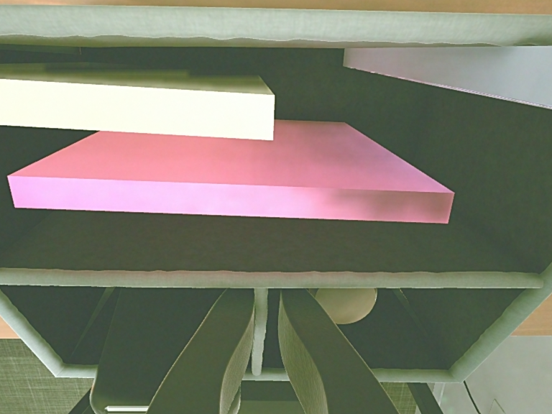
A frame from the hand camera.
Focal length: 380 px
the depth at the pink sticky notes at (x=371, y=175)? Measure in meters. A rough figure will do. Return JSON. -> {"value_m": 0.10}
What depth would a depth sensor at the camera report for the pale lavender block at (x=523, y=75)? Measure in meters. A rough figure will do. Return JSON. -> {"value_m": 0.06}
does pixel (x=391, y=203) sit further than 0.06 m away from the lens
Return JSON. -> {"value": true}
